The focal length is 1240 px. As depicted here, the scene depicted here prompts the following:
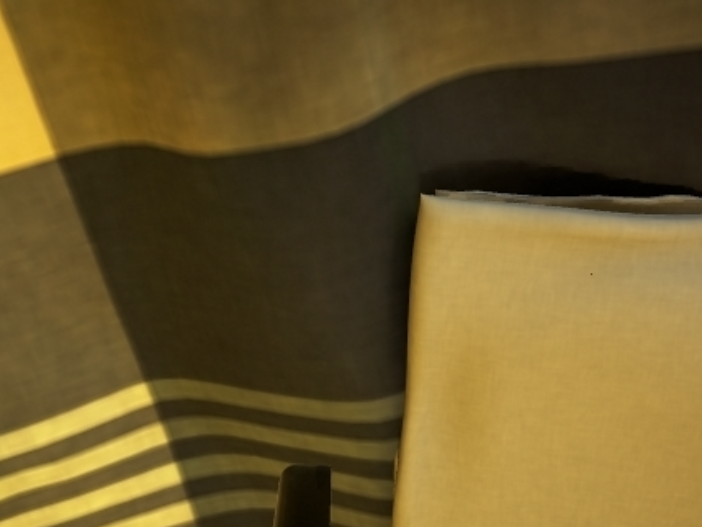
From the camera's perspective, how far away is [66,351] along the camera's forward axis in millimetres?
275

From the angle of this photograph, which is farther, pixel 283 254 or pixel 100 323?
pixel 100 323

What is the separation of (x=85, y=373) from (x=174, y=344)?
22 millimetres

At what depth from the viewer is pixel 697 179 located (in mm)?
248

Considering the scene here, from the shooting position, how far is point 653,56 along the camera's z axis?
0.774ft

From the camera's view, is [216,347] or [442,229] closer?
[442,229]

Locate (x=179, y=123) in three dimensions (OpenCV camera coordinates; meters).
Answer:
(-0.032, -0.026, 0.233)

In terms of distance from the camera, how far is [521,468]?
26.1 centimetres

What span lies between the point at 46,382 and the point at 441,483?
0.297ft

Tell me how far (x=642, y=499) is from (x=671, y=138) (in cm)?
7.7

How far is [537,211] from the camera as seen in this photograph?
0.787 ft

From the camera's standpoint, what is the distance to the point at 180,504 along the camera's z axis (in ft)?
0.98

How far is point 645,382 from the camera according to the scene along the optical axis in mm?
248

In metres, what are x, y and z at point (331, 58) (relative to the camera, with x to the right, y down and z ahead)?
(-0.004, -0.037, 0.224)

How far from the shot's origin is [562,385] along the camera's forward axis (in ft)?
0.82

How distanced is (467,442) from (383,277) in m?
0.04

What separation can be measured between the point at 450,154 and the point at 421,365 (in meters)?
0.04

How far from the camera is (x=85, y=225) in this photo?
261 millimetres

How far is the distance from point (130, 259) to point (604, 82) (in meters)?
0.10

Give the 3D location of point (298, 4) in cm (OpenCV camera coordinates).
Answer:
(-0.9, -4.6, 21.9)
